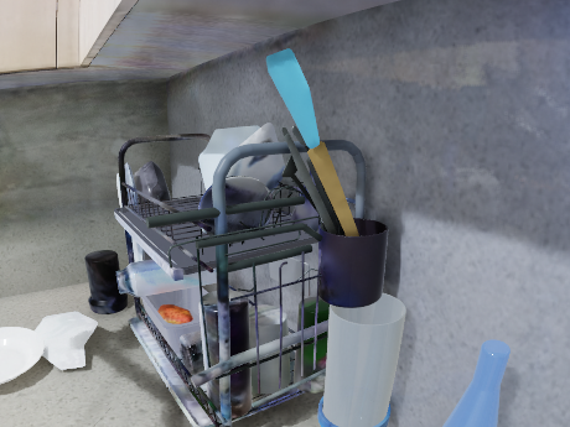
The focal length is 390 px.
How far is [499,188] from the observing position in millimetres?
354

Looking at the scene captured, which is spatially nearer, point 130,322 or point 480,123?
point 480,123

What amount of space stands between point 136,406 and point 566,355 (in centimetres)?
60.7

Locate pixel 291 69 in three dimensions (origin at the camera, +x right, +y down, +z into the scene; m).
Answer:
(0.007, -0.122, 0.320)

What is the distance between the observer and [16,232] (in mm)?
907

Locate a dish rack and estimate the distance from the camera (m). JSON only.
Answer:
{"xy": [357, 282], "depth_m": 0.437}

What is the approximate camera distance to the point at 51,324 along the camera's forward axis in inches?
27.89

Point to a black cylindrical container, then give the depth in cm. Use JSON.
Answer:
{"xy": [104, 288], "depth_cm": 85.8}

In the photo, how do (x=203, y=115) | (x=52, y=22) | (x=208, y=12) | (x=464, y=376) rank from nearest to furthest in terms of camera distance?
(x=464, y=376)
(x=208, y=12)
(x=52, y=22)
(x=203, y=115)

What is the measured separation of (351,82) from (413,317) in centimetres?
31.4

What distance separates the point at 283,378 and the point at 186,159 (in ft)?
2.19

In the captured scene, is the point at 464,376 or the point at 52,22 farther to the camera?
the point at 52,22

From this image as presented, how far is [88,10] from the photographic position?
1.884 ft

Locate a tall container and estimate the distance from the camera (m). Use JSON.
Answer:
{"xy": [372, 368], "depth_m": 0.429}

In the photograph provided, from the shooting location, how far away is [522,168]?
33.0 cm

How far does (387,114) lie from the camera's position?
46.1 cm

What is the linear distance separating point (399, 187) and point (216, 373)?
1.004 feet

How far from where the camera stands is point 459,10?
0.35m

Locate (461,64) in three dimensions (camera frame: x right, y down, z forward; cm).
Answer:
(18.7, -15.3, 36.4)

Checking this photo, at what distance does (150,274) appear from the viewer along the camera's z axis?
0.70 meters
